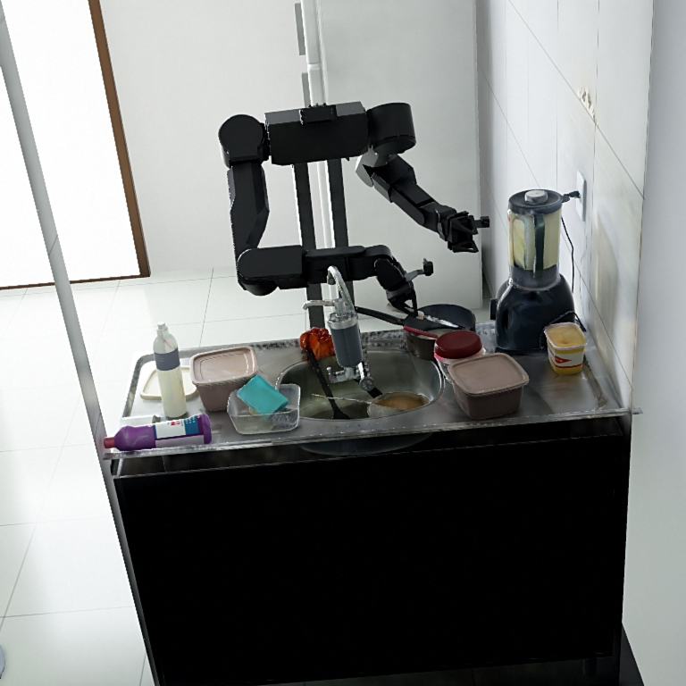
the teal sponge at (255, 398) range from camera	262 cm
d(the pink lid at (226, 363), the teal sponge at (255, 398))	16 cm
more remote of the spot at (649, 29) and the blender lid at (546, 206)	The blender lid at (546, 206)
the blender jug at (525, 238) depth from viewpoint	271 cm
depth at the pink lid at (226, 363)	273 cm
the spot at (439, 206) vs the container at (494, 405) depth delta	56 cm
